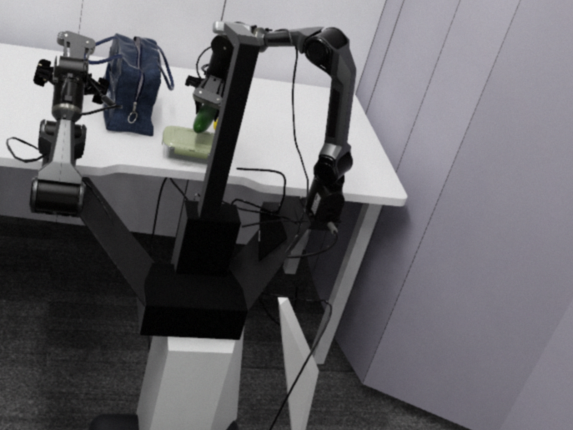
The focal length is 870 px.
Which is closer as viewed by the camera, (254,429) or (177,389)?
(177,389)

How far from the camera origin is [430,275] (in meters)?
2.39

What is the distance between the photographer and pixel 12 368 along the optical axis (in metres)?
2.42

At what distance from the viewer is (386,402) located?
267.9 centimetres

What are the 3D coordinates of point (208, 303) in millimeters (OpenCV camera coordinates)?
(-167, 190, 1863)

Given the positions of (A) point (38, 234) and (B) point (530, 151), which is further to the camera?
(A) point (38, 234)

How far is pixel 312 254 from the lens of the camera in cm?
197.3

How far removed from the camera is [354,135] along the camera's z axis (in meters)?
2.53

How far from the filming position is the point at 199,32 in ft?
8.47

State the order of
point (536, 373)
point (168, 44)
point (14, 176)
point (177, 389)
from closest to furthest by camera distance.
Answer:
point (177, 389)
point (536, 373)
point (168, 44)
point (14, 176)

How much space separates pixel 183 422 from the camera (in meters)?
2.00

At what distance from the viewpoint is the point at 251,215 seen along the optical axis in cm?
301.0

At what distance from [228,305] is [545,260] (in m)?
0.89

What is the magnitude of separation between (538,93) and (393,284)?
2.291 ft

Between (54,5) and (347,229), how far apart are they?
3.637 feet

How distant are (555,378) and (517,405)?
182 mm

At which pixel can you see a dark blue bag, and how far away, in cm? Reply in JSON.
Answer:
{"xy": [140, 94], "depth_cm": 216.4}

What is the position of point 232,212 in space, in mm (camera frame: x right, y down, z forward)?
(-118, -5, 1893)
